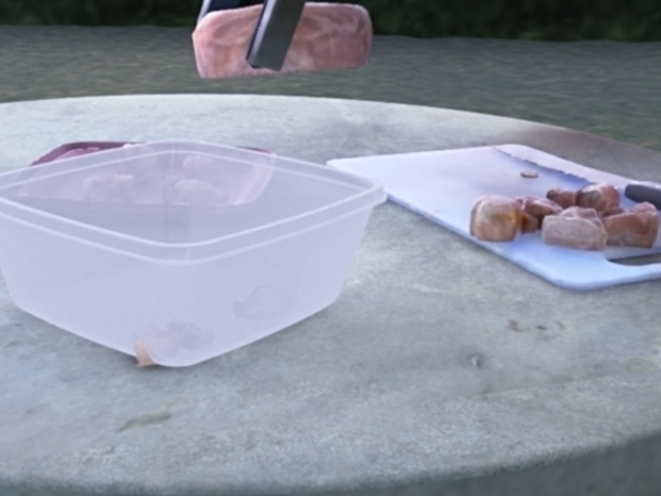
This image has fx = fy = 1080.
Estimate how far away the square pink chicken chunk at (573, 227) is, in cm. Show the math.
Physical size ≈ 3.7 cm
Opposite edges: (541, 225), (604, 230)
Size in pixels = sqrt((604 - 541)^2 + (230 - 225)^2) = 63 px
Depth = focal length * physical size / size in pixels = 1080 * 3.7 / 63 = 63.4 cm
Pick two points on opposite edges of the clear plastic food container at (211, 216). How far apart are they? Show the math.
Physical size ≈ 18.3 cm
Opposite edges: (7, 285), (370, 213)
Size in pixels = sqrt((370 - 7)^2 + (285 - 213)^2) = 370 px
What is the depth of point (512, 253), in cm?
63.7
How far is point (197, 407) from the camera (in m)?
0.451
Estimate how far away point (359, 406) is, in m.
0.454
